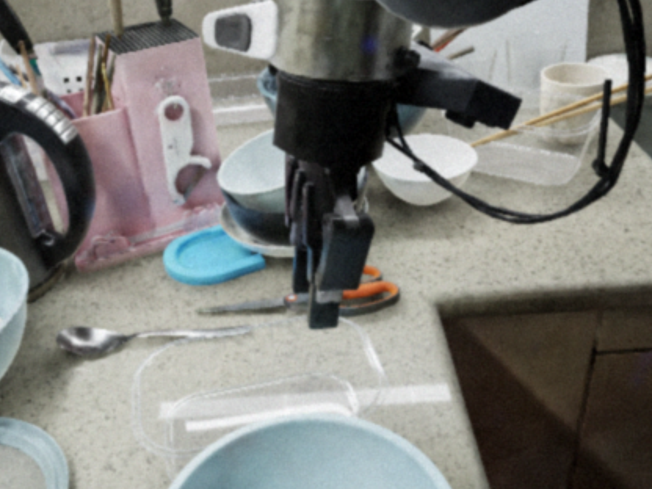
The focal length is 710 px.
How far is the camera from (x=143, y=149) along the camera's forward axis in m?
0.799

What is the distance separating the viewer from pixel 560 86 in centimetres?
95.6

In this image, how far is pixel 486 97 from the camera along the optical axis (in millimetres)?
423

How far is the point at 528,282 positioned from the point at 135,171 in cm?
44.9

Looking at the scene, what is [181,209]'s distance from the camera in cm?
85.4

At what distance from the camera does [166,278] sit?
788 mm

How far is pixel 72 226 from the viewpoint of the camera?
28.72 inches

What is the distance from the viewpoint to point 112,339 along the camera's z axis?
2.290 feet

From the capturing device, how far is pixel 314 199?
467 millimetres

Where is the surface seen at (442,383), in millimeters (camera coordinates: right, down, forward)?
(100, 121, 629)

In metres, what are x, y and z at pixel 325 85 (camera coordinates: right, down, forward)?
(-0.002, -0.094, 0.420)

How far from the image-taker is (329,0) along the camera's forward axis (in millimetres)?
392

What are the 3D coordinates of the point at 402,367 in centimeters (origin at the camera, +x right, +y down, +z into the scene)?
(6.7, 11.1, 64.8)
